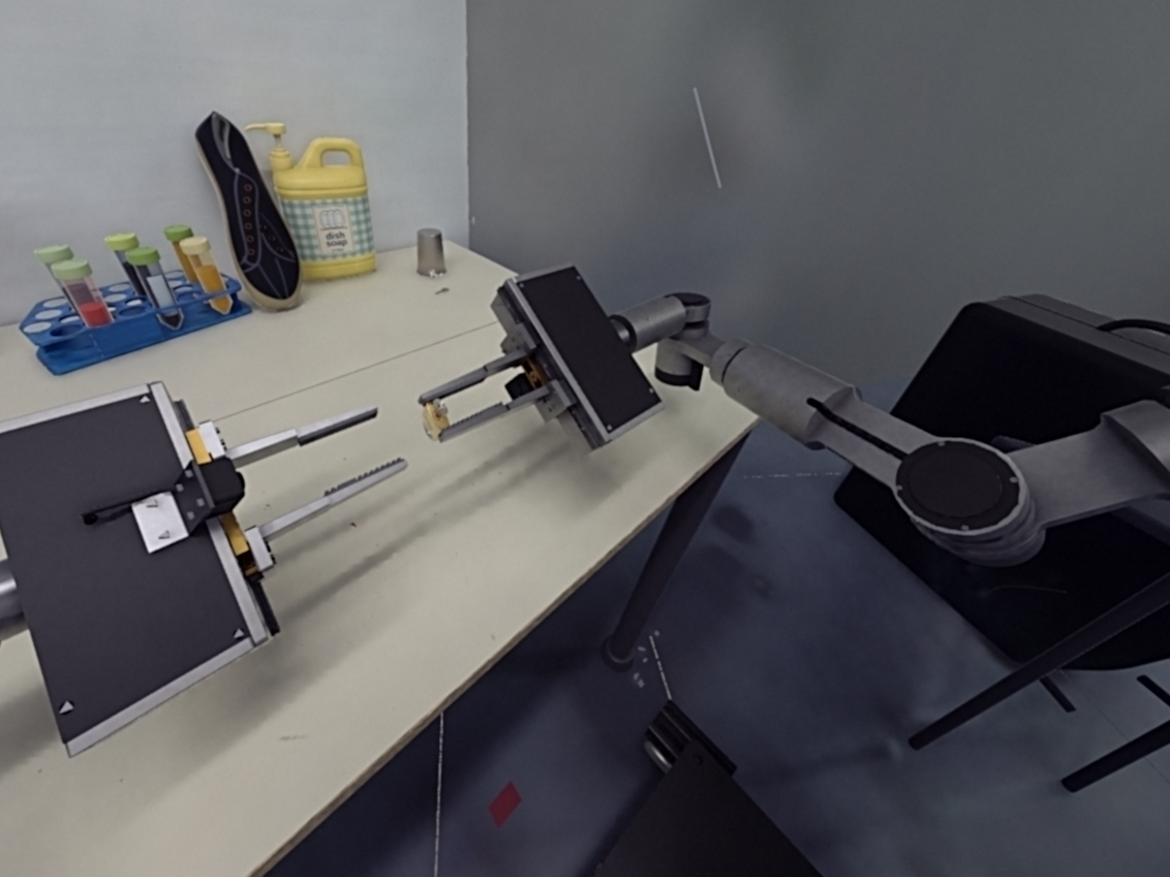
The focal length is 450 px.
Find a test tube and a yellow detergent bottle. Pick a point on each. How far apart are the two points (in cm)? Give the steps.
Test tube: pixel (91, 303), depth ≈ 55.4 cm
Yellow detergent bottle: pixel (338, 241), depth ≈ 80.3 cm
Difference across the image ≈ 25.3 cm
Depth difference = 80.3 - 55.4 = 24.9 cm
Distance = √(difference across the image² + depth difference²) = √(25.3² + 24.9²) = 35.5 cm
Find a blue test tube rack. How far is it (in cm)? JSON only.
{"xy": [59, 349], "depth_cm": 59.2}
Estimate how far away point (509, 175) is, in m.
1.065
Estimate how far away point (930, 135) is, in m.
1.376
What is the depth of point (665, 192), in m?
1.214
